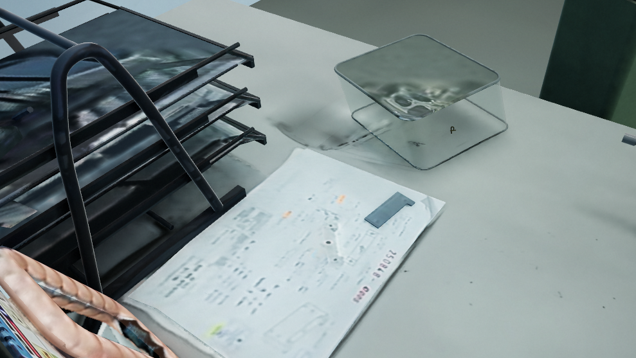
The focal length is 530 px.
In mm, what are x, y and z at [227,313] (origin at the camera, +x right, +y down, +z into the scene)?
(-94, 141, 549)

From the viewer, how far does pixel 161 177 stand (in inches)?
24.19

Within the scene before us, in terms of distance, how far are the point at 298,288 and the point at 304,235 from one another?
7.6 cm

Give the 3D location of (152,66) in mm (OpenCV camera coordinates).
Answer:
(-191, -130, 606)

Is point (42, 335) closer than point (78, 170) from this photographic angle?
Yes

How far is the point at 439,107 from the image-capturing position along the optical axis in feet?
2.190

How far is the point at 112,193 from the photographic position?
0.598m

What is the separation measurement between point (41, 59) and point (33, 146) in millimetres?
188

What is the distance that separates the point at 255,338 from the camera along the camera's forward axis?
0.526 metres

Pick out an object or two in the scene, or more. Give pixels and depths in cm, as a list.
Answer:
- flat blue-grey plate (381, 216): 63.8 cm
- clear plastic container (419, 107): 67.3 cm
- paper sheet (289, 295): 56.2 cm
- black mesh tray rack (105, 146): 57.5 cm

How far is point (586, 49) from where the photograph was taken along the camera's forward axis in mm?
821

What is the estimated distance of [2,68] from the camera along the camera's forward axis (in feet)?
2.053

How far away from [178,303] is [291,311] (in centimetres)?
12.3

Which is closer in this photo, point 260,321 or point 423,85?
point 260,321

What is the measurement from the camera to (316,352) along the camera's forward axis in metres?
0.510

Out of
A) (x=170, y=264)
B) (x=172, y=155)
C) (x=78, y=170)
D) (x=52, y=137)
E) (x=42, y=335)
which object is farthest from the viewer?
(x=172, y=155)

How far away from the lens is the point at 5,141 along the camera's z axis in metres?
0.493

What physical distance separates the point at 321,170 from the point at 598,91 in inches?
18.33
